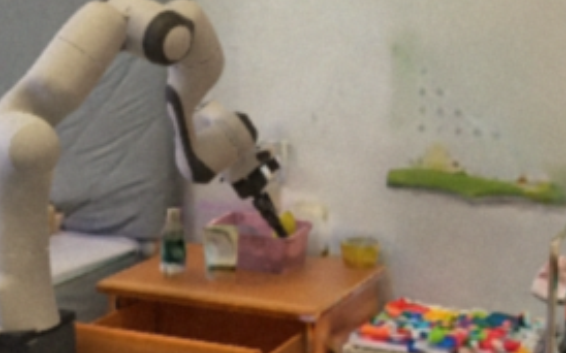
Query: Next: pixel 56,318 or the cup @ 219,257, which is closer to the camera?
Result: Pixel 56,318 is nearer the lens.
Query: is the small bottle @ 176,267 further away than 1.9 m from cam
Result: yes
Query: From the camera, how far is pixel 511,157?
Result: The camera is 2.6 m from pixel 511,157.
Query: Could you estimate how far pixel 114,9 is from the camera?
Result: I'd say 2.1 m.
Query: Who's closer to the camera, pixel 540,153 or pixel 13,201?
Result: Looks like pixel 13,201.
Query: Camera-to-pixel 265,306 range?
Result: 2.4 m from the camera.
